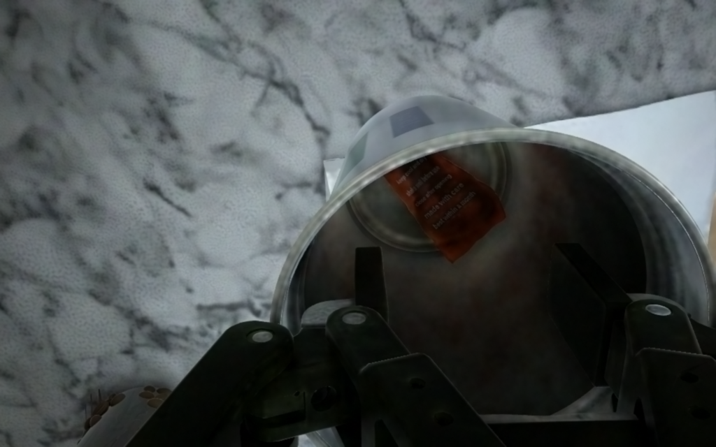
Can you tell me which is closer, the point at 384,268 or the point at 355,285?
the point at 355,285

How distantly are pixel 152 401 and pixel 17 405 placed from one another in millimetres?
99

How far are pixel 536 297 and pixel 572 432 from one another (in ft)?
0.368

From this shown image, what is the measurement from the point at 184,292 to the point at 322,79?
0.510ft

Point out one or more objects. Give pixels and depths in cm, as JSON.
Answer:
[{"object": "red packet", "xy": [435, 182], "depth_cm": 23.4}]

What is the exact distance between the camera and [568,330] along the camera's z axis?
15.5cm

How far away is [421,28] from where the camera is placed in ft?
1.067

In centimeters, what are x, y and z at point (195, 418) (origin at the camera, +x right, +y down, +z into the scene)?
(-2.5, 3.0, 9.5)

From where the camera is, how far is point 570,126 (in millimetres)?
344

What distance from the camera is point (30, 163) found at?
1.124 feet

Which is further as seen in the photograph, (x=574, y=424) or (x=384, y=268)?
(x=384, y=268)

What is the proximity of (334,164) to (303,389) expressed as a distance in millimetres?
238

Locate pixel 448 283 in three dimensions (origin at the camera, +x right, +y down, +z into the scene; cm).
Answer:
(3.5, 2.3, 23.6)

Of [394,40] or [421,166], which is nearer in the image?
[421,166]

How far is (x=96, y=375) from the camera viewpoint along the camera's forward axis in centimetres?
39.4

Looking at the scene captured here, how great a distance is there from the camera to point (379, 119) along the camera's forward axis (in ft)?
0.692

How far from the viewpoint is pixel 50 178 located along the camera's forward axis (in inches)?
13.64

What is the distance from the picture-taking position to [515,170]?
9.32 inches
